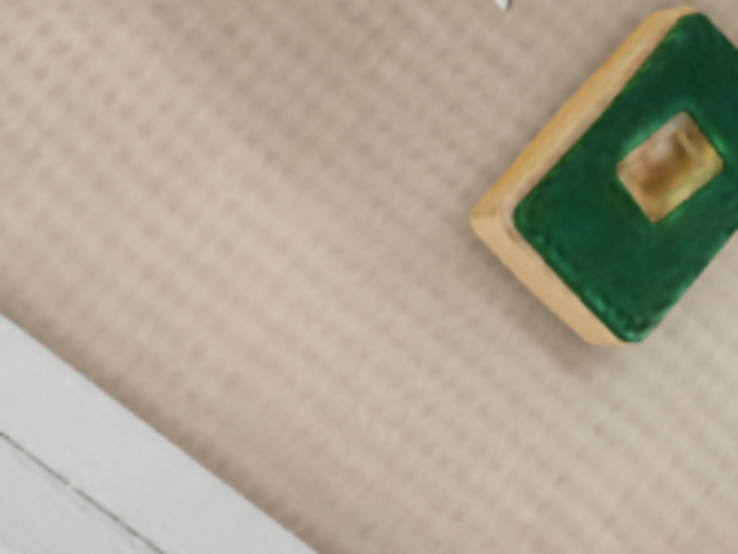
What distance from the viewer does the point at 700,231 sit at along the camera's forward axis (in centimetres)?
87.7

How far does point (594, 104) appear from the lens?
0.870 metres

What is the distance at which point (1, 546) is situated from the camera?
78.0 centimetres

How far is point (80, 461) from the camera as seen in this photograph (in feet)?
2.597

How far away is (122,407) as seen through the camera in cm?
79.8

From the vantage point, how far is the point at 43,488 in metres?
0.786
